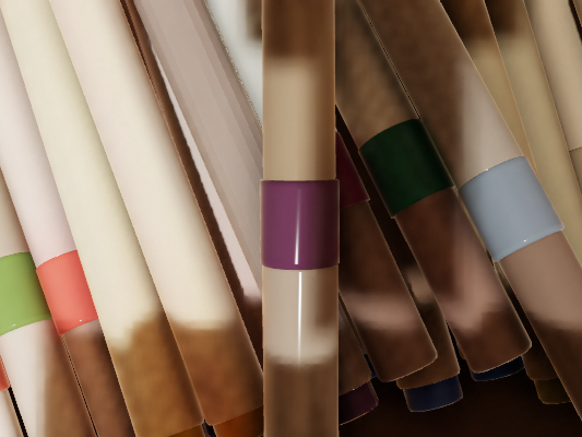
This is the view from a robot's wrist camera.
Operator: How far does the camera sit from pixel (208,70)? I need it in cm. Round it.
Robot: 13 centimetres
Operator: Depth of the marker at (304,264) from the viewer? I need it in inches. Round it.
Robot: 4 inches
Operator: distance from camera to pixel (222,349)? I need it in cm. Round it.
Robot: 12 centimetres
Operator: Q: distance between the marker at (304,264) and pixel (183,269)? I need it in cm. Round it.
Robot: 2 centimetres
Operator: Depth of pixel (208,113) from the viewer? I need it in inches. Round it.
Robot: 5 inches
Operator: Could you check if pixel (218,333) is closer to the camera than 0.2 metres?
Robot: yes
